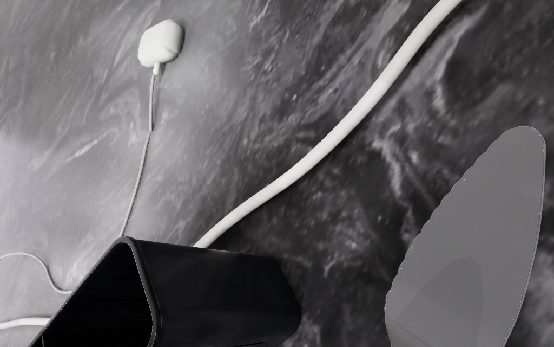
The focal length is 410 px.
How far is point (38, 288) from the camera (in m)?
0.51
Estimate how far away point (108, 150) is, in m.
0.48
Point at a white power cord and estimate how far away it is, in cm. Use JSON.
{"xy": [336, 136], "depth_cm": 24.6}
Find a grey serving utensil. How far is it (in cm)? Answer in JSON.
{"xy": [449, 271], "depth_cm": 20.8}
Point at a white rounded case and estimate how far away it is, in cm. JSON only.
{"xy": [157, 43], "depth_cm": 41.9}
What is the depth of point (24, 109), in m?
0.71
